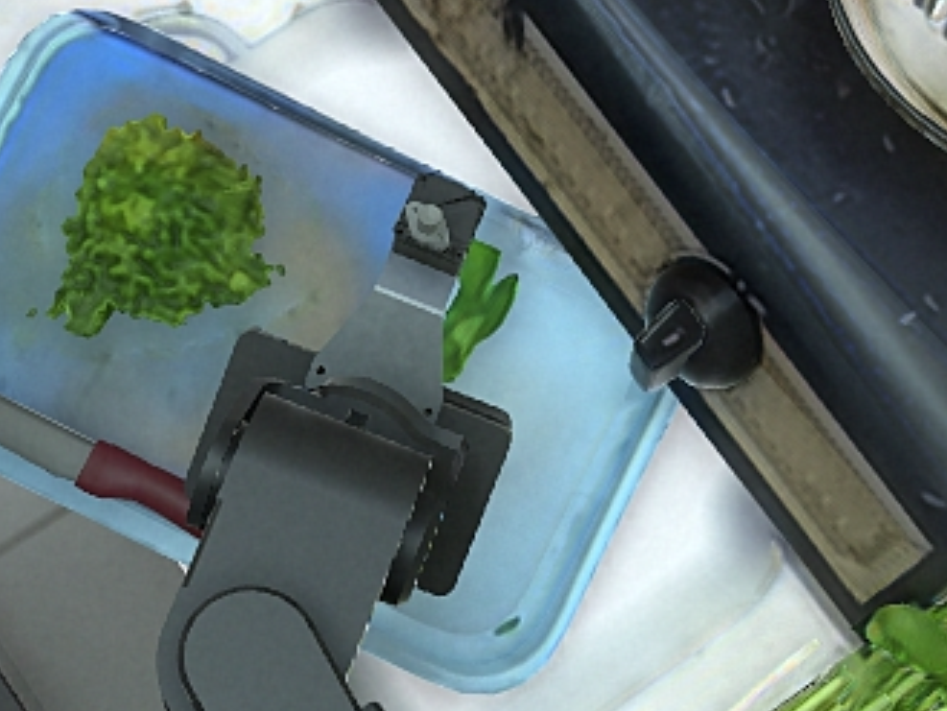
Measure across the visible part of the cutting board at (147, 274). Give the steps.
True size ≈ 15.4 cm
Endpoints: (71, 428), (241, 89)
Size in the image = sqrt((241 - 71)^2 + (428 - 89)^2) = 379 px
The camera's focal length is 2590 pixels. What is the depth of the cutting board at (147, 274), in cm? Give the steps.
Depth = focal length * true size / size in the image = 2590 * 15.4 / 379 = 105.2 cm
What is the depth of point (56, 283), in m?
1.030
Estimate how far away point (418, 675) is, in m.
1.029
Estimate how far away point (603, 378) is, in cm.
107.2
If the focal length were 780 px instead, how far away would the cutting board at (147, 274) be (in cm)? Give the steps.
Depth = focal length * true size / size in the image = 780 * 15.4 / 379 = 31.7 cm
